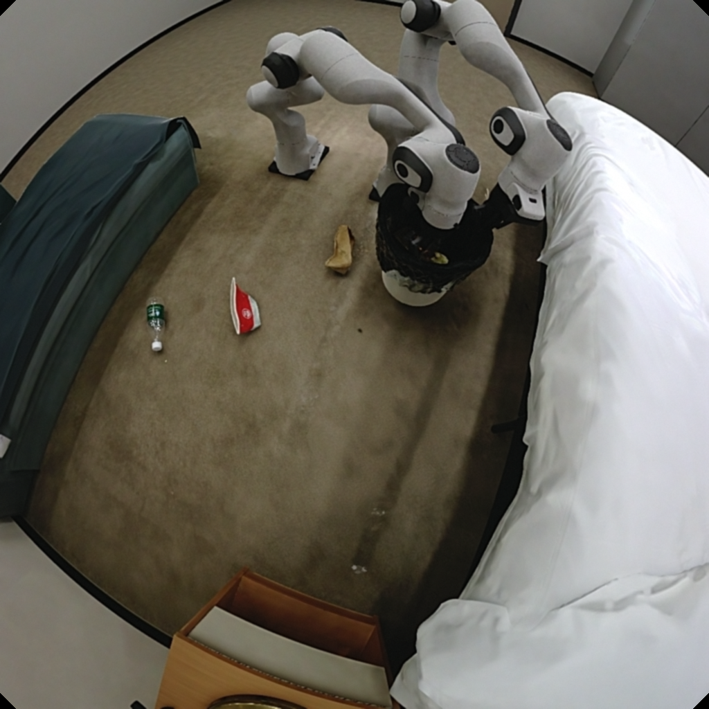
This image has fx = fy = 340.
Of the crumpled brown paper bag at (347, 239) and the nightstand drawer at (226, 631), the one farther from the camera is the crumpled brown paper bag.
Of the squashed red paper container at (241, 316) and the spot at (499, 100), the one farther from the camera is the spot at (499, 100).
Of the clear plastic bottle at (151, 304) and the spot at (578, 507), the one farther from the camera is the clear plastic bottle at (151, 304).
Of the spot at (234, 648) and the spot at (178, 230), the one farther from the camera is the spot at (178, 230).
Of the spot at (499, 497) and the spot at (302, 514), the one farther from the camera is the spot at (302, 514).
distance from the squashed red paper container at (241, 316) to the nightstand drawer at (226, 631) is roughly 31.0 inches
